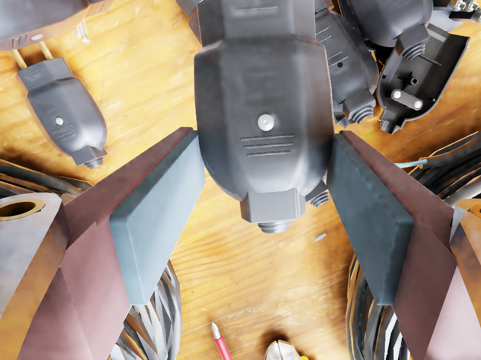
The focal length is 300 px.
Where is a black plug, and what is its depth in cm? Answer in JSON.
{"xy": [284, 156], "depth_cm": 9.0}
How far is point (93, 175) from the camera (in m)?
0.240
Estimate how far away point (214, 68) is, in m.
0.087
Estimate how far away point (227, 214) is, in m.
0.255
